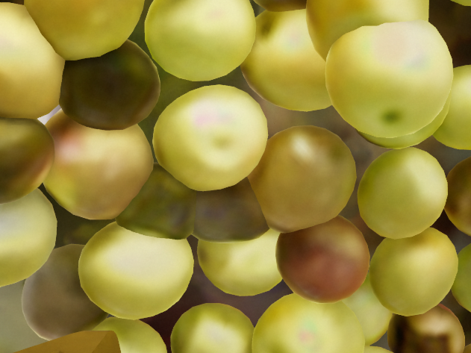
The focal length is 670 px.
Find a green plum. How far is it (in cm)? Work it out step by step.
Location: (205, 25)
Endpoints: (151, 56), (251, 5)
Size in pixels = sqrt((251 - 151)^2 + (56 - 5)^2) = 112 px
True size: about 3.6 cm
Depth = focal length * true size / size in pixels = 670 * 3.6 / 112 = 21.5 cm
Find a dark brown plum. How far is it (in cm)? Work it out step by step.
Location: (104, 101)
Endpoints: (60, 107), (158, 72)
Size in pixels = sqrt((158 - 60)^2 + (107 - 72)^2) = 104 px
True size: about 3.2 cm
Depth = focal length * true size / size in pixels = 670 * 3.2 / 104 = 20.6 cm
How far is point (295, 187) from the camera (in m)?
0.233
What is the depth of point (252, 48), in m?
0.220
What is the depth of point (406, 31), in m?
0.185
